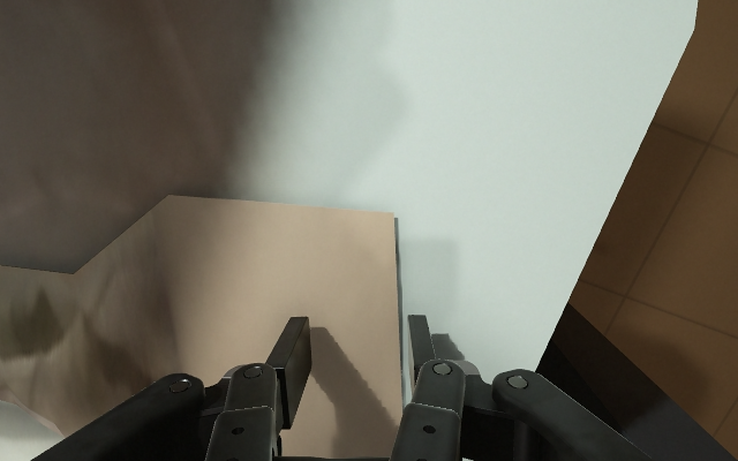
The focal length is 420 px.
please estimate depth for pixel 52,286 Answer: Estimated at 17.1cm.
I want to know how far pixel 37,332 is from the camera. Answer: Close to 17.5cm.
What depth does the camera see pixel 511,425 at? Answer: 10.3cm from the camera.
